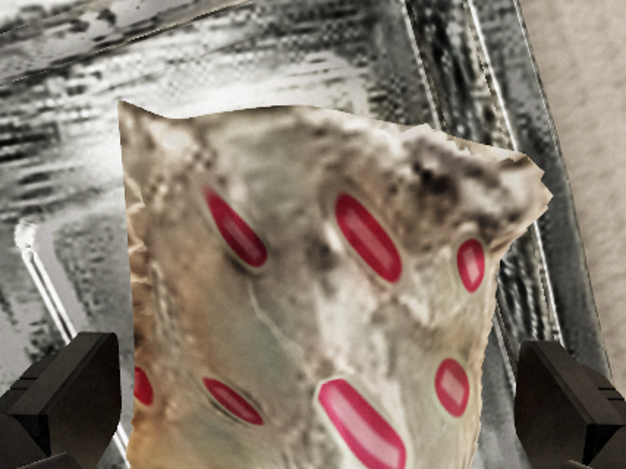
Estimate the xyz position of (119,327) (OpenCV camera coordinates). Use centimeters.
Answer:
(-5.3, 2.5, 18.8)

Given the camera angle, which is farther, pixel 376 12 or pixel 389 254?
pixel 376 12

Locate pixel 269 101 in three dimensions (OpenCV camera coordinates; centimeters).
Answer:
(-1.1, -3.4, 17.5)

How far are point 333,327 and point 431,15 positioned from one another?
81 millimetres

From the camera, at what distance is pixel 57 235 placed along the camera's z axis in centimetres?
18.0

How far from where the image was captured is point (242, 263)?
14.0 cm

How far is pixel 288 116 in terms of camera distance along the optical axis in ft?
0.450

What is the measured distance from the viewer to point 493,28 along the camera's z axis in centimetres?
15.9

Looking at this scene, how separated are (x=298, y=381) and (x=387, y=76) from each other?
0.081 meters

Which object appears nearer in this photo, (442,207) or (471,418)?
(442,207)

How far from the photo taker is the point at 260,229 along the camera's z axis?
0.137 meters

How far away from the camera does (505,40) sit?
16.0 cm

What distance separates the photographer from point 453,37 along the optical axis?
0.164 meters

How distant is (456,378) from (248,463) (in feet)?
0.179

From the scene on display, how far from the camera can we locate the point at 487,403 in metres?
0.202

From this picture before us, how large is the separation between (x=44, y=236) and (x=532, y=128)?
0.127 meters
